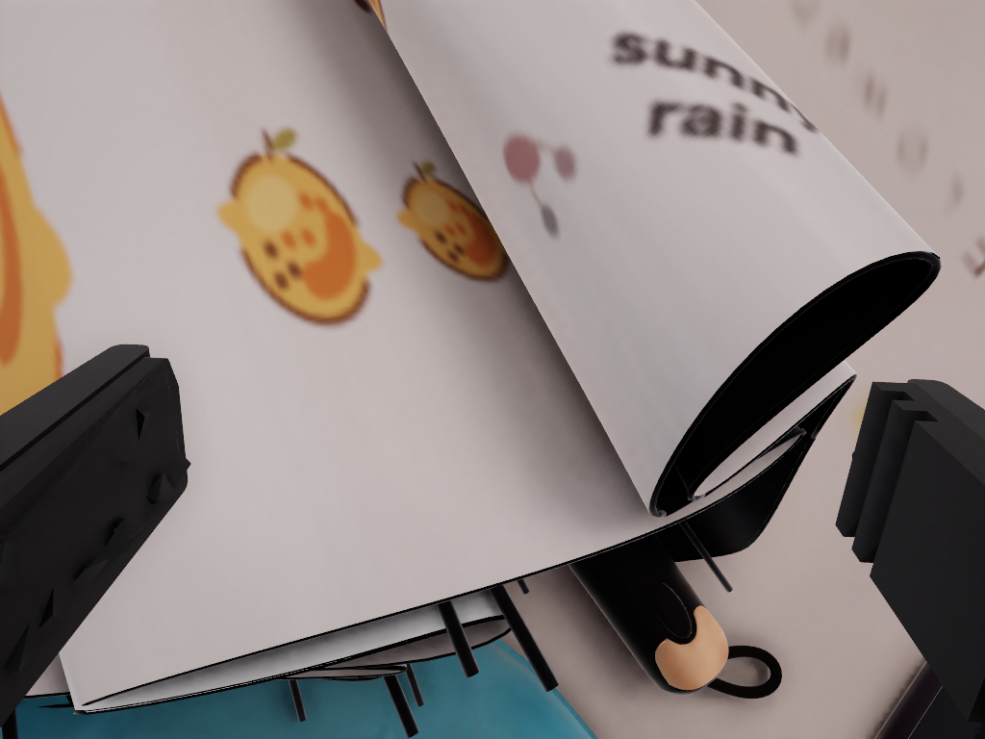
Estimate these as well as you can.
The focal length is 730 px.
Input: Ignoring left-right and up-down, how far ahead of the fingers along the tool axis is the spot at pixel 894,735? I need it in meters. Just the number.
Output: 0.157
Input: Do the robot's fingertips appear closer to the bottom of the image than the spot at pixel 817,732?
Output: no
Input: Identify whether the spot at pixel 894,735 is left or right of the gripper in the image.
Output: right
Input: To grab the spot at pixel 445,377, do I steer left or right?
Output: left
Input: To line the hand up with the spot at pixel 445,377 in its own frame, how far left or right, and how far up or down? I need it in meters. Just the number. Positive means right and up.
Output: (-0.013, -0.017)
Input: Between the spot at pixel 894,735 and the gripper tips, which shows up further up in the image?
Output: the gripper tips
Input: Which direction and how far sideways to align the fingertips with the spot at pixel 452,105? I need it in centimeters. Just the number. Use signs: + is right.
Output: -1.2
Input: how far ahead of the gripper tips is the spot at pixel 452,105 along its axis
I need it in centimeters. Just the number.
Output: 6.3
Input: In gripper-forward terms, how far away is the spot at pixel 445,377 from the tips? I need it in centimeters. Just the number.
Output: 5.2
